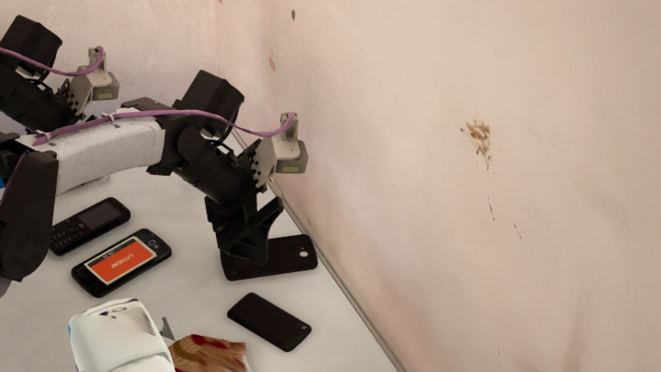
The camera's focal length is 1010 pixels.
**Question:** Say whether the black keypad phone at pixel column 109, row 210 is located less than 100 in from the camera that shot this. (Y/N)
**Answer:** Y.

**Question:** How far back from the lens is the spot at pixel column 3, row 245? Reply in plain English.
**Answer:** The spot at pixel column 3, row 245 sits 38.4 in from the camera.

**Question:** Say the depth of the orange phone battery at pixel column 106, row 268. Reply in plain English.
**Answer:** The orange phone battery at pixel column 106, row 268 is at a depth of 54.5 in.

